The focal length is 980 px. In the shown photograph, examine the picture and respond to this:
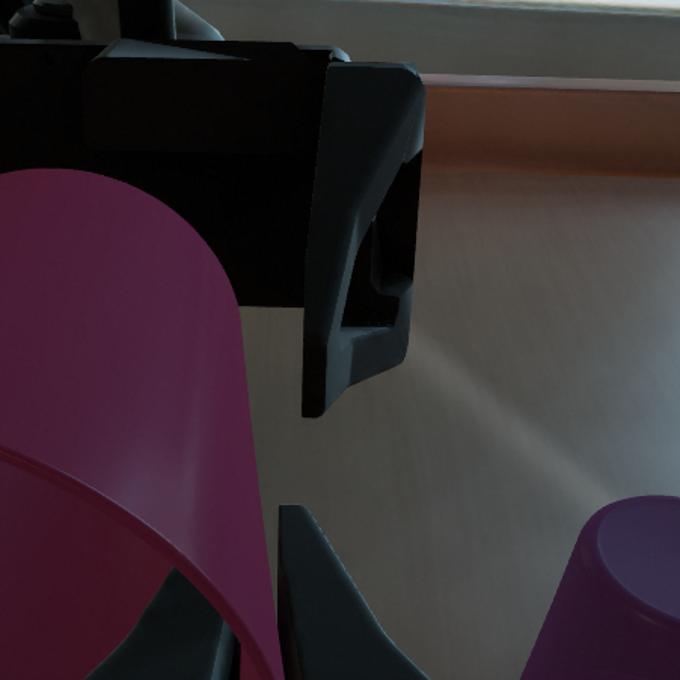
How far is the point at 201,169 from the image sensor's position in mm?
232

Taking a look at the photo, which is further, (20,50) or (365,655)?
(20,50)

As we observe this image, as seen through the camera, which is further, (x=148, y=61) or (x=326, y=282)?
(x=148, y=61)

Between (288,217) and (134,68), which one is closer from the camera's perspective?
(134,68)

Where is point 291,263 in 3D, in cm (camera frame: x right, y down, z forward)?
(-1.2, -1.9, 24.4)

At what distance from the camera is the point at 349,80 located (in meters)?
0.193

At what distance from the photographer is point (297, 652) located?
0.078 meters

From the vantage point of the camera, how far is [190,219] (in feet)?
0.781

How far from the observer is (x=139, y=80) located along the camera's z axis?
0.201m

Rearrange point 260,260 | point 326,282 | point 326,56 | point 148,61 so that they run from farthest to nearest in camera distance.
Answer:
point 260,260, point 326,56, point 148,61, point 326,282

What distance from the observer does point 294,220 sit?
9.40 inches

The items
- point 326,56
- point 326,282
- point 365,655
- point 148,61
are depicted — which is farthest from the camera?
point 326,56

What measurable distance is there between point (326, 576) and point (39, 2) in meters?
0.262

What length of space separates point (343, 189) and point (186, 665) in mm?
110

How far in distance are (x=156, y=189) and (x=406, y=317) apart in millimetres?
69

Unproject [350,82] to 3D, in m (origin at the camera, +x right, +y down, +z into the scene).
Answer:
(0.002, -0.051, 0.192)

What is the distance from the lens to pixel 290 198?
0.775 feet

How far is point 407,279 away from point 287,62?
0.054 meters

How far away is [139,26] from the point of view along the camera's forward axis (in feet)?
0.763

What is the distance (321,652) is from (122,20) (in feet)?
0.637

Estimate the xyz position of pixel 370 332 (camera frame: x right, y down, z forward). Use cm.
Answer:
(0.6, -0.2, 19.6)

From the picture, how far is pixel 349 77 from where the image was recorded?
0.193 metres

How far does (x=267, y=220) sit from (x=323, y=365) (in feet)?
0.318
